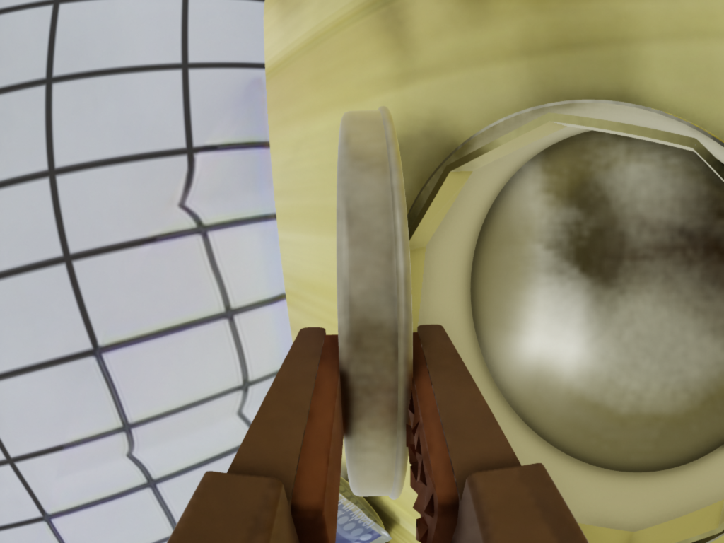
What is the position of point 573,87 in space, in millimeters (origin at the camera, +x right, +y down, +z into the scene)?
(53, -46, 75)

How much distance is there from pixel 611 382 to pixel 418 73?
11.2cm

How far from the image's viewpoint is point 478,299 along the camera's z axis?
0.11 meters

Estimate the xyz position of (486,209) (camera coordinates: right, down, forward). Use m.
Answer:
(0.036, -0.018, 0.103)

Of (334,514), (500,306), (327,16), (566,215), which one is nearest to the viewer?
(334,514)

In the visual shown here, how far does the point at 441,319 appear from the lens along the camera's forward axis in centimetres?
10.8

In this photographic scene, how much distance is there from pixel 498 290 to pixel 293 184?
133 mm

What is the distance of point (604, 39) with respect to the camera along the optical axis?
0.211 ft

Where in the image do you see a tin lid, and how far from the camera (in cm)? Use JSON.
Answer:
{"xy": [363, 138], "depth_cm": 6.1}

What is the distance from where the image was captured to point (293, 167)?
195 mm

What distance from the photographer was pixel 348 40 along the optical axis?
0.448 feet

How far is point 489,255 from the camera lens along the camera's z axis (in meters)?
0.11

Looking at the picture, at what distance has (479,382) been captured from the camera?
0.11m

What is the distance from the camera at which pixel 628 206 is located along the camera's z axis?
0.232 ft

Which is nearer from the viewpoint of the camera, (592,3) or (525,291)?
(592,3)

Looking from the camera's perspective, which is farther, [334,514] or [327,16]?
[327,16]

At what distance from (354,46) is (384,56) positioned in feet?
0.07

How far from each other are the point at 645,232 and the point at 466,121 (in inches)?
2.40
